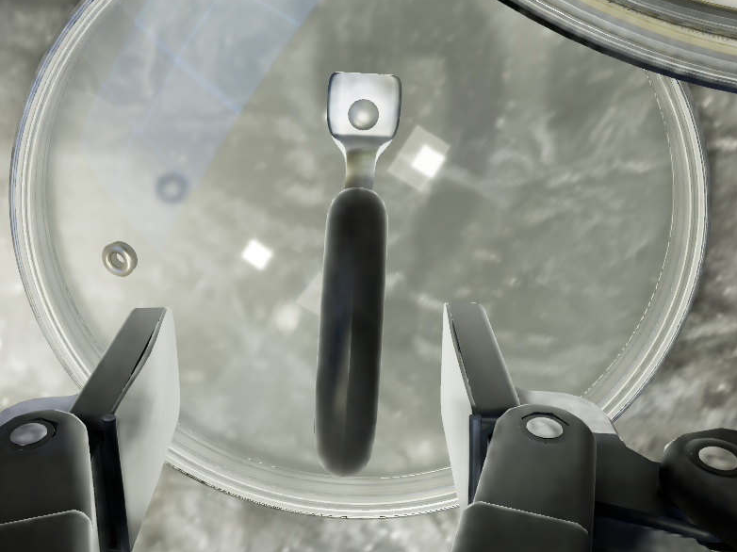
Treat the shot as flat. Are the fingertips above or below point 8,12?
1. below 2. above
1. below
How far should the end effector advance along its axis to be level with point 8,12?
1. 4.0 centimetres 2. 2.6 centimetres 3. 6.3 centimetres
3. 6.3 centimetres
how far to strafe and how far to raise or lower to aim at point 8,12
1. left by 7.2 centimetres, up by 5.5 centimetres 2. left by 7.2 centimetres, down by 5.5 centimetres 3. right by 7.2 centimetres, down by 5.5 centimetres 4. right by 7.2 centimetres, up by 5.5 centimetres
1. left by 7.2 centimetres, up by 5.5 centimetres
